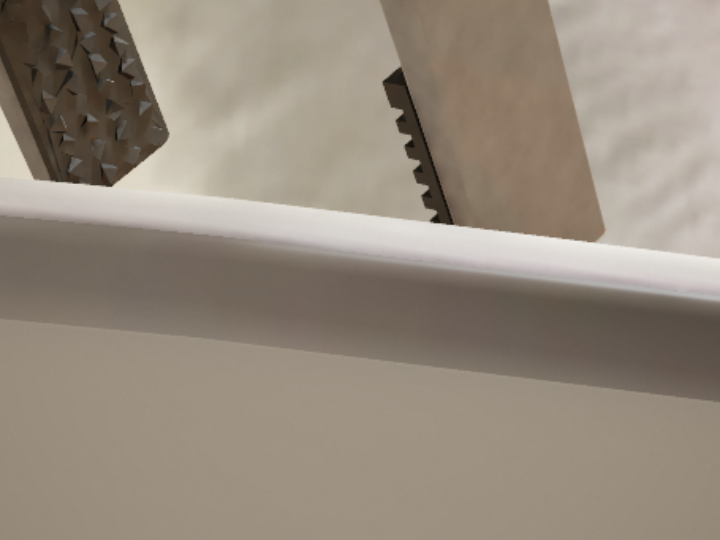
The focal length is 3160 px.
<question>what is distance of the surface at (619, 29) to the camera
Report lengths in metres. Answer in a sentence.</question>
<answer>The surface at (619, 29) has a depth from the camera of 0.622 m.</answer>
<question>Which one is closer to the lens, the surface at (333, 167) or the surface at (530, 86), in this image? Answer in a sentence.</question>
<answer>Weighing the surface at (333, 167) against the surface at (530, 86) for camera distance, the nearer is the surface at (530, 86).</answer>
<question>Depth estimate for the surface at (163, 528), please. Report lengths in metres. Answer in a sentence.</question>
<answer>From where the picture was taken, the surface at (163, 528) is about 0.387 m away.</answer>
<question>How far does the camera sit from the surface at (303, 146) (metres)? Answer in a sentence.</question>
<answer>Measured from the camera, the surface at (303, 146) is 0.648 m away.</answer>
<question>If I'm looking through this camera, how far away is the surface at (168, 108) (metres)? Answer in a sentence.</question>
<answer>In this image, the depth of the surface at (168, 108) is roughly 0.653 m.</answer>
<question>Distance of the surface at (163, 528) relative to the surface at (333, 167) (metres)? Answer in a sentence.</question>
<answer>Going straight from the surface at (333, 167) to the surface at (163, 528) covers 0.267 m.</answer>
<question>Give the 3D distance separating the surface at (168, 108) and the surface at (303, 146). Report lengths in metres. Reply in plain English.</question>
<answer>Straight-line distance, the surface at (168, 108) to the surface at (303, 146): 0.029 m.</answer>
